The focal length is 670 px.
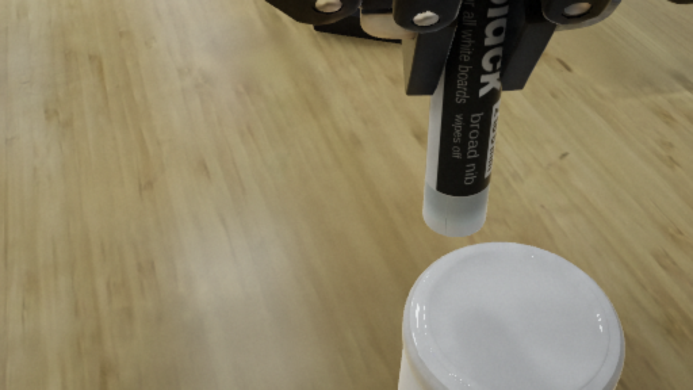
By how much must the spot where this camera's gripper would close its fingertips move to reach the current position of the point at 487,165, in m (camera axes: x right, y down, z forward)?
(0.008, 0.027, 0.006)

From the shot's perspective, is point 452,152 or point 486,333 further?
point 486,333

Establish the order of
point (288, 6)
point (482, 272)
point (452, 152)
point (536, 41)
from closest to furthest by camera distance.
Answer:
point (288, 6), point (536, 41), point (452, 152), point (482, 272)

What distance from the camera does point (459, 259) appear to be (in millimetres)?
222

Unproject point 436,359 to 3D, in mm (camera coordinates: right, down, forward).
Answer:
(26, 48, 197)

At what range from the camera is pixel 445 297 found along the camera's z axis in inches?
8.37

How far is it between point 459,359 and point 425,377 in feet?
0.04

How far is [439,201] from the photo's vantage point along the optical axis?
184 millimetres

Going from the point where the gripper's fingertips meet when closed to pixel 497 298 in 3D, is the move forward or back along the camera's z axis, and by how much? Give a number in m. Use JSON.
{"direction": "forward", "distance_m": 0.042}

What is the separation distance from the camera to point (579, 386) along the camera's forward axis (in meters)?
0.19

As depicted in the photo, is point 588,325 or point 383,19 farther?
point 588,325

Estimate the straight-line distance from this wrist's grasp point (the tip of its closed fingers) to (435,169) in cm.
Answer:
3.0

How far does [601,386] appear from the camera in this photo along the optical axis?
190 millimetres

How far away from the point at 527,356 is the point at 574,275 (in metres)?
0.04

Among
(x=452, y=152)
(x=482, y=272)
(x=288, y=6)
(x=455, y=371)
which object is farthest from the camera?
(x=482, y=272)

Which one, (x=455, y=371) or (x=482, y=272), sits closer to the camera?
(x=455, y=371)

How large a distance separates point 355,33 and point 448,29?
1.131ft

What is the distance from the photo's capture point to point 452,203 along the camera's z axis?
0.597 feet

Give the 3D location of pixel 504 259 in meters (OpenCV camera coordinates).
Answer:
(0.052, 0.021, 0.223)

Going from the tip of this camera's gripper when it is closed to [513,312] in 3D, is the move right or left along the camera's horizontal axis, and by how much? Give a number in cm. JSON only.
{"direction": "right", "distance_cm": 2.3}

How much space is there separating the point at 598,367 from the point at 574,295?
2.6cm

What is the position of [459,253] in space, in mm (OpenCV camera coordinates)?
(38, 20, 225)

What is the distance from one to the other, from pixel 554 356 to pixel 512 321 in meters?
0.02

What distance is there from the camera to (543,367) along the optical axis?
0.19 m

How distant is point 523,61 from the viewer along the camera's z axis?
0.492 ft

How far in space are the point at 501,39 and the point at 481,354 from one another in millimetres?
94

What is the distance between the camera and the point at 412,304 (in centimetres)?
21.2
